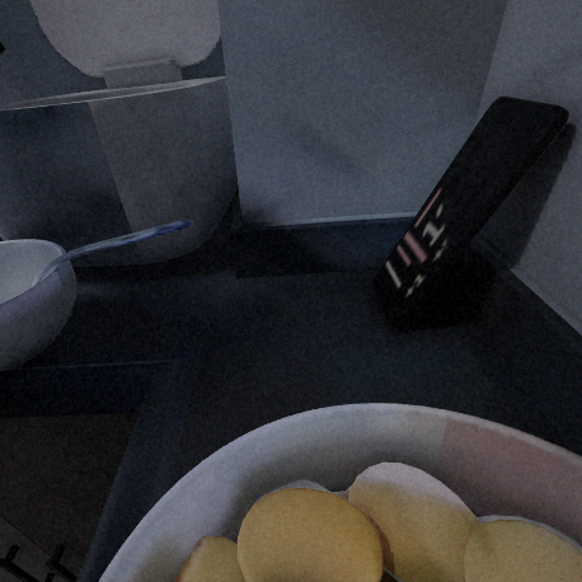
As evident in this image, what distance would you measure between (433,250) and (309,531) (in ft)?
0.707

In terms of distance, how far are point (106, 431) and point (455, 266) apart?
328 millimetres

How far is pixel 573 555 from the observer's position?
0.103m

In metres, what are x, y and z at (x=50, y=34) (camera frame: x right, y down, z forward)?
(-0.339, -0.336, 0.528)

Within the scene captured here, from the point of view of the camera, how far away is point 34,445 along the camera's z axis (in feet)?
0.968

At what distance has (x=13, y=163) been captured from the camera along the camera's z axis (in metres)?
0.312

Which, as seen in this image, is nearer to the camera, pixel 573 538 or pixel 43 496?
pixel 573 538

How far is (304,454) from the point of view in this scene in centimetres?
13.4

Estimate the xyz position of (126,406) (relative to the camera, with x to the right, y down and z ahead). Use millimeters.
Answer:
(-134, 96, 252)

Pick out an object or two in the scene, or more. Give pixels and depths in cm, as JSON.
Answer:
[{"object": "ladle", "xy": [163, 231], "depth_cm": 26.0}, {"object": "black electronic gadget", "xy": [395, 286], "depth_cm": 29.9}]

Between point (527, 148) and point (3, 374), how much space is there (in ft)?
1.227

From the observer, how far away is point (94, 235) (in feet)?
1.128

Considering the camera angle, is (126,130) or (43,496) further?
(43,496)

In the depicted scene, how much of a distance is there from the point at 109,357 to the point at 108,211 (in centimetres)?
14.8

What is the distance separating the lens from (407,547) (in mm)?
107

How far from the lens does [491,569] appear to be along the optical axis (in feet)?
0.330

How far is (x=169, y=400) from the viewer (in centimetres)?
21.7
